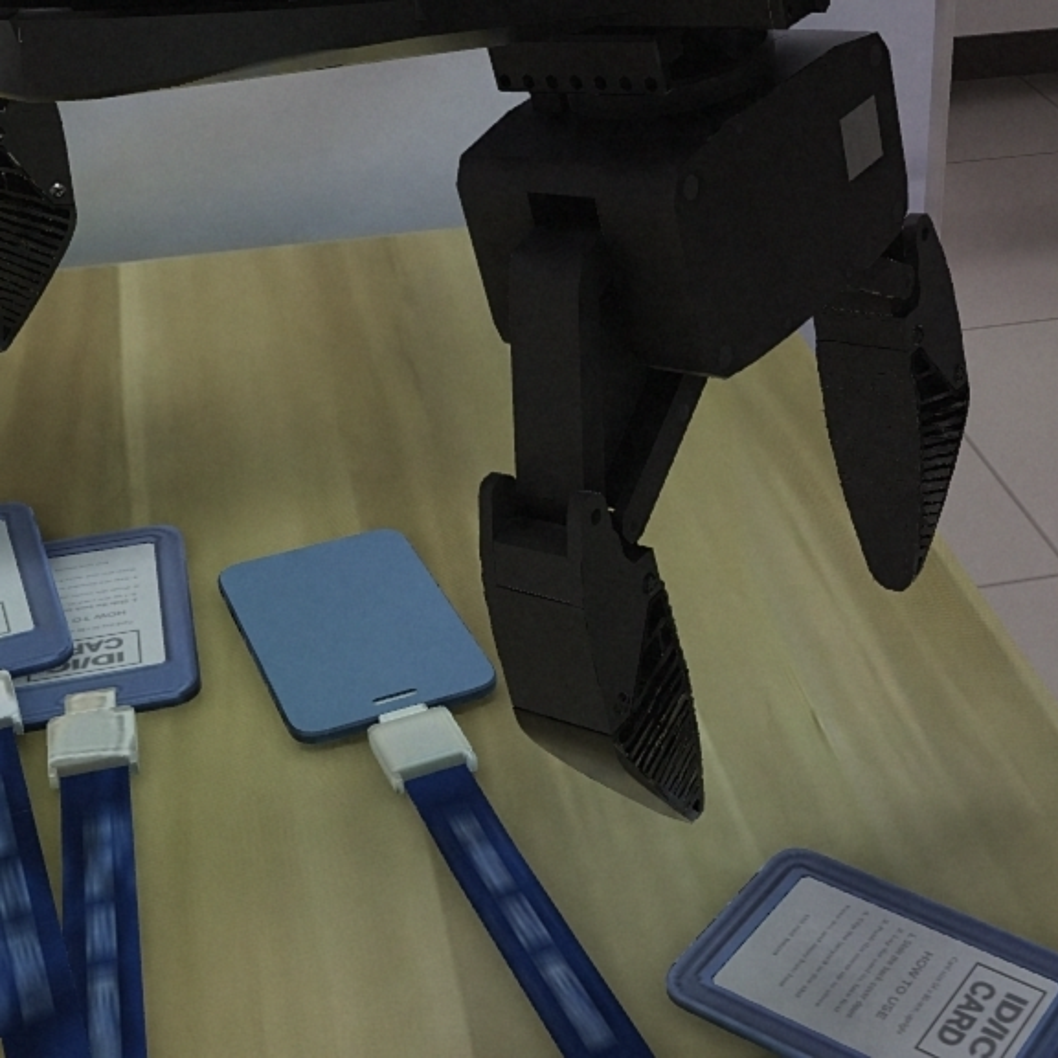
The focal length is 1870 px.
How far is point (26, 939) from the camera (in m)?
0.508
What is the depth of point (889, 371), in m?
0.449
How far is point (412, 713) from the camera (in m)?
0.589
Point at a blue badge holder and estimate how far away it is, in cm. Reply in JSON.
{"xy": [877, 979], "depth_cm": 49.3}
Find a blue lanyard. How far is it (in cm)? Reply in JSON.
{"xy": [522, 917], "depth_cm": 51.6}
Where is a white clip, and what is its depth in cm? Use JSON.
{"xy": [74, 750], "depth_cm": 57.3}
